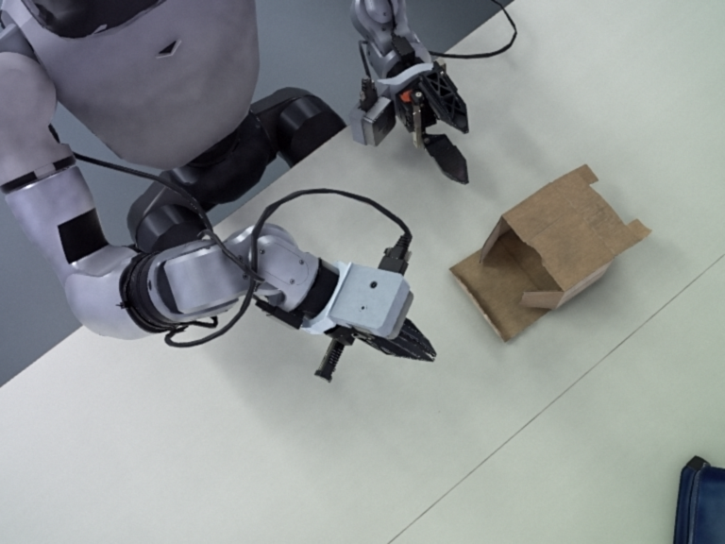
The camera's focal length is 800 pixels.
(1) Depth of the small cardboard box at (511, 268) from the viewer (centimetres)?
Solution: 87.1 centimeters
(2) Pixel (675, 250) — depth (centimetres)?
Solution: 86.4 centimeters
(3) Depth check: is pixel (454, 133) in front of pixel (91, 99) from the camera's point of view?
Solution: no
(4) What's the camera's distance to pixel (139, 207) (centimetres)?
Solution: 105.5 centimeters
